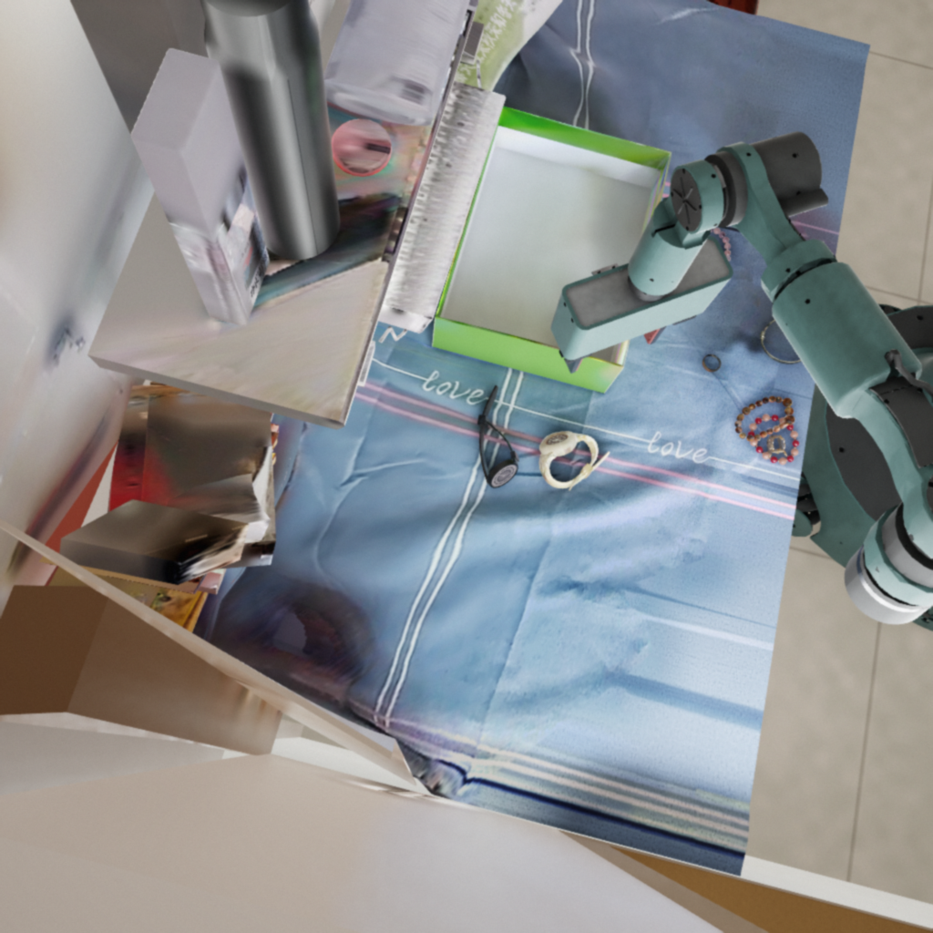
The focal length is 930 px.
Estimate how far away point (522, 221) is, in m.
1.10
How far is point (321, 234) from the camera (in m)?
0.76
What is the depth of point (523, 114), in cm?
105.5
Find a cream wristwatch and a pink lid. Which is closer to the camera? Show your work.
Cream wristwatch: at (556, 447), depth ≈ 98.8 cm
Pink lid: at (369, 148), depth ≈ 81.4 cm
Compare the depths: 81.4 < 98.8
Closer to the camera: pink lid
